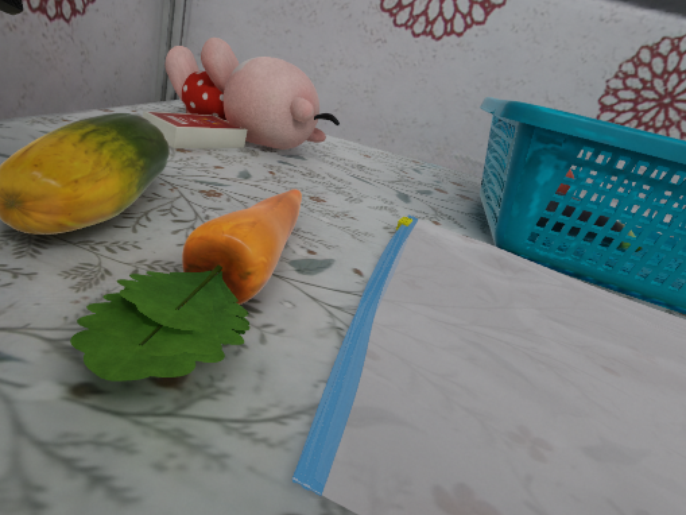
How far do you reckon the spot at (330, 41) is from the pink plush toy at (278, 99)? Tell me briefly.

Close to 30.1 cm.

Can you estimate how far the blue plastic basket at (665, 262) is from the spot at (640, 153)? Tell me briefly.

About 8.3 cm, straight-line.

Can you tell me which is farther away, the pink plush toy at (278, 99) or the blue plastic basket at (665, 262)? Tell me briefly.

My answer is the pink plush toy.

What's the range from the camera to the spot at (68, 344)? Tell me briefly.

Roughly 12.6 cm.

